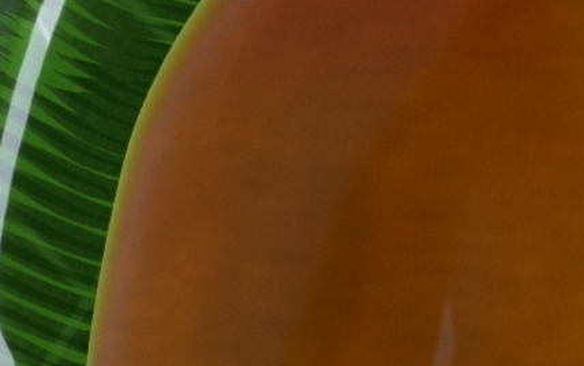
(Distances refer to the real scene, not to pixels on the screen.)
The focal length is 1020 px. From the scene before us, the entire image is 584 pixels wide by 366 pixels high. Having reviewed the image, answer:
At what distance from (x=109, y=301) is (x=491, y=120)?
0.04 m

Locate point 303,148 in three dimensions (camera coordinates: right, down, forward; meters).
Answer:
(0.001, -0.003, 0.082)

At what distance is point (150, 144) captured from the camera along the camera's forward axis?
9.3 cm

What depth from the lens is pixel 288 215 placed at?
0.08 m

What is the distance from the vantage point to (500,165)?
81 millimetres

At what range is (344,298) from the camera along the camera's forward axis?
0.08 metres

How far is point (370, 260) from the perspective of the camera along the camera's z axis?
0.260ft

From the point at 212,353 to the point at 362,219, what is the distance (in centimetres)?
1.6

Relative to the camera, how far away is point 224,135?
8.6 cm

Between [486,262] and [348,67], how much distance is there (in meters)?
0.02

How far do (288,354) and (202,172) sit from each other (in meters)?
0.02

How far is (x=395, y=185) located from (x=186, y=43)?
0.03 meters

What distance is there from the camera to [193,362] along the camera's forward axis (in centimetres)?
8.2

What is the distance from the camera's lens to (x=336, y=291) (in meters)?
0.08

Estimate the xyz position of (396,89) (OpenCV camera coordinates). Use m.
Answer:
(0.008, -0.007, 0.082)

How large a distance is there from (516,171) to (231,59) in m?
0.03

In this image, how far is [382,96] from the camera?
82 mm

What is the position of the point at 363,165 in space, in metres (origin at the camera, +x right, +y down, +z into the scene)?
(0.006, -0.001, 0.081)
